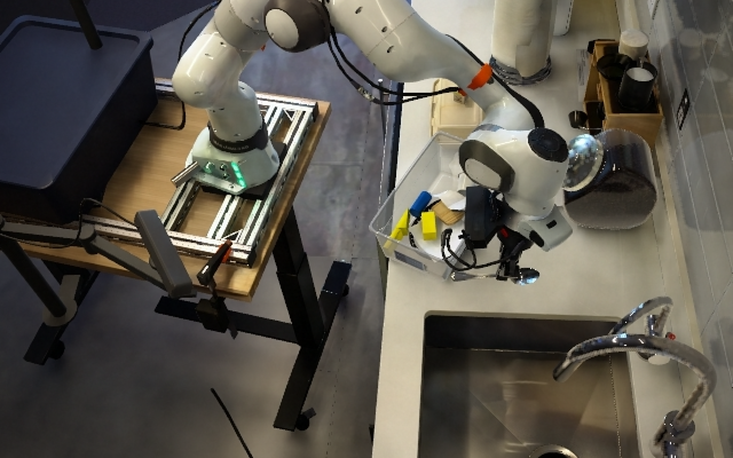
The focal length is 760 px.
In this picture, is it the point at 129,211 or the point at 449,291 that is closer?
the point at 449,291

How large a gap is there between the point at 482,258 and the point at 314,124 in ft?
1.914

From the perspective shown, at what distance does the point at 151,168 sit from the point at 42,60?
0.380m

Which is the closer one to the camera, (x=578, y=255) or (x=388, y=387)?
(x=388, y=387)

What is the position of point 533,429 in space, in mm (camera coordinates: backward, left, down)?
(-1607, -354, 426)

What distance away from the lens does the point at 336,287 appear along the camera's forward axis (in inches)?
100.12

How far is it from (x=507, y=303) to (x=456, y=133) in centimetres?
45.8

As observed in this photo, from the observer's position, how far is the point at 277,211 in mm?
1790

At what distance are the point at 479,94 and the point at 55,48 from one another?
117.0 centimetres

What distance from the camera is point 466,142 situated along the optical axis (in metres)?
1.254

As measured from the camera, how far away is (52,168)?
1.663m

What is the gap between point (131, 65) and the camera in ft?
6.020

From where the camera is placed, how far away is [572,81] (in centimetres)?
199.9

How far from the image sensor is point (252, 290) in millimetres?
1678

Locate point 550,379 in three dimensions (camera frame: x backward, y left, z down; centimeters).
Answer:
(-167.0, -40.5, 33.2)

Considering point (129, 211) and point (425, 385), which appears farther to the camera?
point (129, 211)

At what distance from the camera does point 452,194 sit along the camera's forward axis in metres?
1.761
